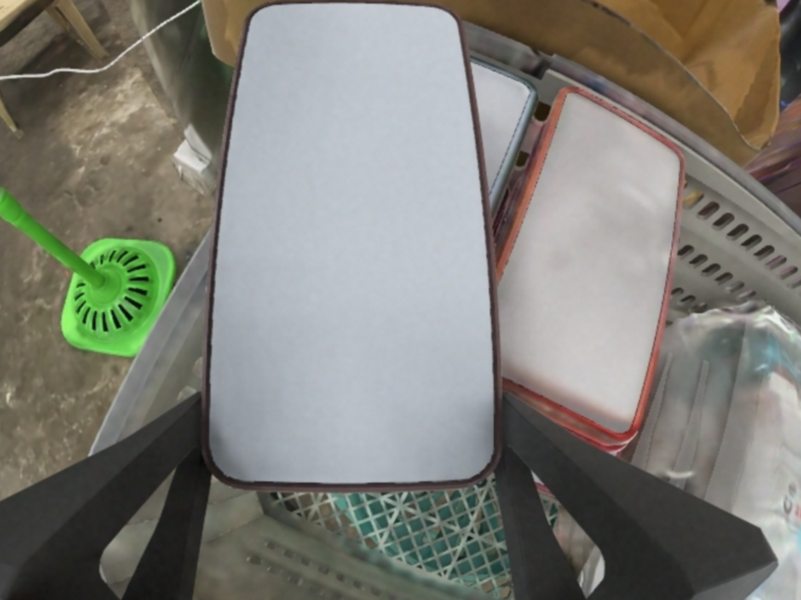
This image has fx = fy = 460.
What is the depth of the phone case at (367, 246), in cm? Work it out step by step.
Physical span ≈ 7.3 cm
Endpoints: (209, 246), (493, 246)
Span in pixels = 493 − 209 = 284 px
Depth = focal length × physical span ÷ span in pixels = 460 × 7.3 ÷ 284 = 11.8 cm
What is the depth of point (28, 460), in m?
0.892
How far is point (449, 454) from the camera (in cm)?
10.6
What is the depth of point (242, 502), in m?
0.321
